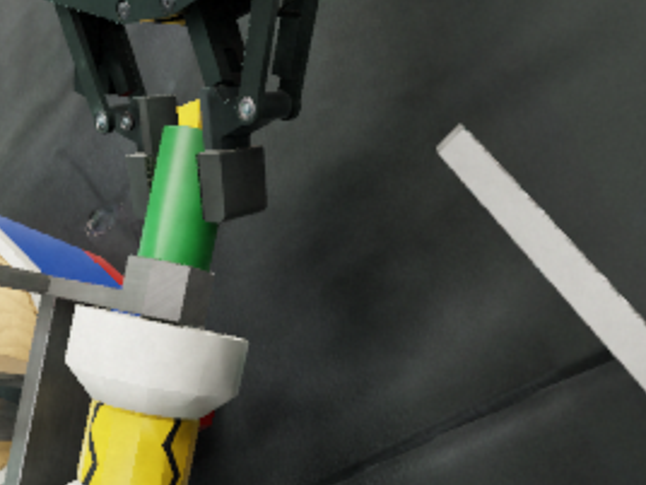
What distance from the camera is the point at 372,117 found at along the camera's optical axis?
29.0cm

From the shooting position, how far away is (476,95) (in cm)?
26.6

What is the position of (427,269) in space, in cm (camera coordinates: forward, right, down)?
(25.9, 3.9, 1.2)

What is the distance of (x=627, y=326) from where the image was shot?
0.133m

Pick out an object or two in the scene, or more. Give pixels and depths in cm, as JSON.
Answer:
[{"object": "yellow cylinder", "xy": [155, 454], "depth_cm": 17.0}]

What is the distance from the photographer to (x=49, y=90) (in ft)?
1.407

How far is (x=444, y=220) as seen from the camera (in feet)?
0.853

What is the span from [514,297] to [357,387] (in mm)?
69

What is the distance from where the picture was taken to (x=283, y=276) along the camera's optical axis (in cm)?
29.5

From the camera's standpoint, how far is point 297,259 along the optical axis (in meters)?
0.293

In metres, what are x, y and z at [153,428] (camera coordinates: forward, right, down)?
(0.170, -0.045, 0.050)

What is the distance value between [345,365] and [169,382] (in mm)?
114

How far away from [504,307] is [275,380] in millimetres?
102

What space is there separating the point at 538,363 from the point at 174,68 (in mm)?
242

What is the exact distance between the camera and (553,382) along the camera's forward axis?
0.225 metres
